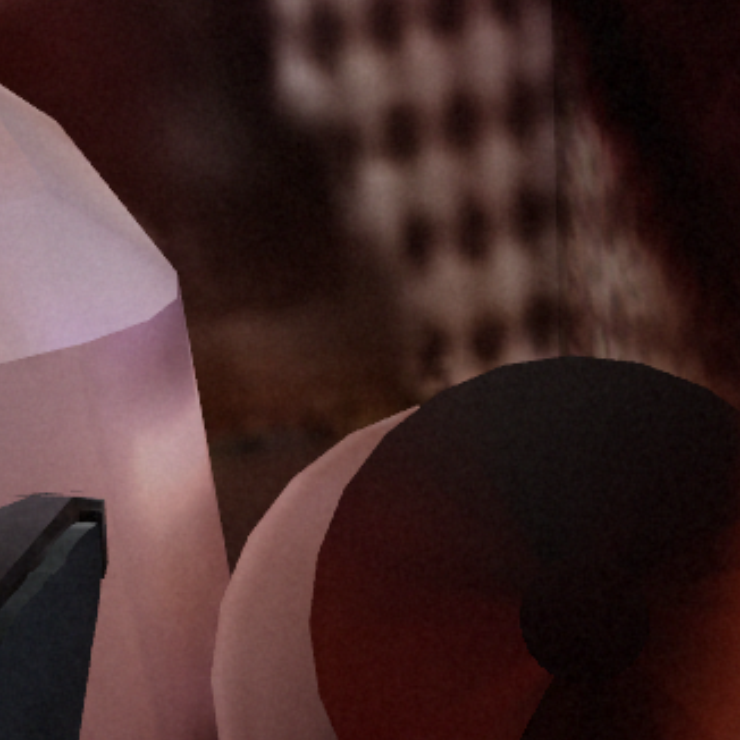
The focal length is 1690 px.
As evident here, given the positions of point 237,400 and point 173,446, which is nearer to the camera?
point 173,446

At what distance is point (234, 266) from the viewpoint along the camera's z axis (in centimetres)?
27.6

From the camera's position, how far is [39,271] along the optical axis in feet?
0.566

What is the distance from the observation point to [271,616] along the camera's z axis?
143 mm

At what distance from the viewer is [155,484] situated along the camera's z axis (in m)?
0.180

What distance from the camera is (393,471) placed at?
0.349 ft

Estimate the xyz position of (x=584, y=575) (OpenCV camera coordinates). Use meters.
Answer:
(0.013, 0.013, 0.104)

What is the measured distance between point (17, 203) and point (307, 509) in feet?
0.166

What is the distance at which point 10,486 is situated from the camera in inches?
6.79

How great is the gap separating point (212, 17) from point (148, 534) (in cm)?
10.6

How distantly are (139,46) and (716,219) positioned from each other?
0.091 meters

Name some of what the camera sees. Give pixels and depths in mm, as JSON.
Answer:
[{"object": "bottle", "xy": [663, 609], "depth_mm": 104}]

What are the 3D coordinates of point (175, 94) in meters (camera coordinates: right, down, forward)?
(-0.030, -0.042, 0.264)

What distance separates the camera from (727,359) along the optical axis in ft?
0.787

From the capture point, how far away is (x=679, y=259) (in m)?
0.246
